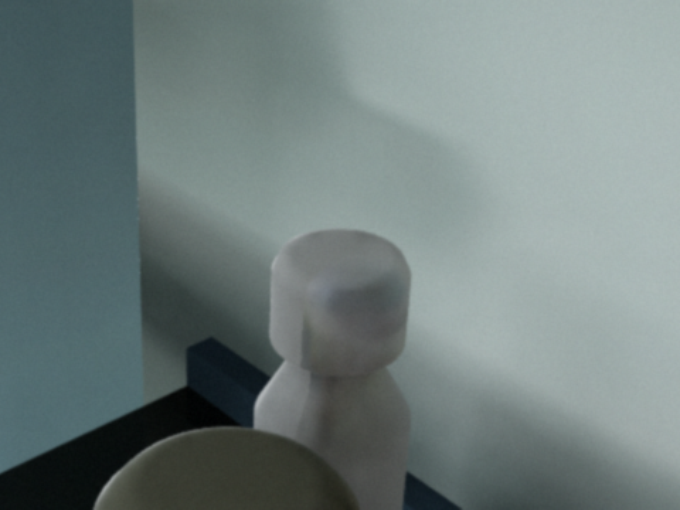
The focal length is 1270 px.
camera to point [259, 458] distance pls
Use millimeters. -> 599mm.
Quick sanity check: point [298, 493] more than 1000mm out from the camera? Write 1 for yes and 0 for no. -> 0
Please tell me the depth of point [165, 495] as seen from the camera. Use millimeters. -> 573mm.
Could you work out the distance between point [393, 316] and point [315, 286] (millimeters)? -> 44mm.
Work out how far point [393, 316] is from the camera's viewpoint. Use millimeters. -> 635mm.
What's the z-distance of point [305, 303] from the camera (millimeters)? -> 623mm.
In this picture, how far from the camera is point [336, 352] (millimeters)? -> 631mm.
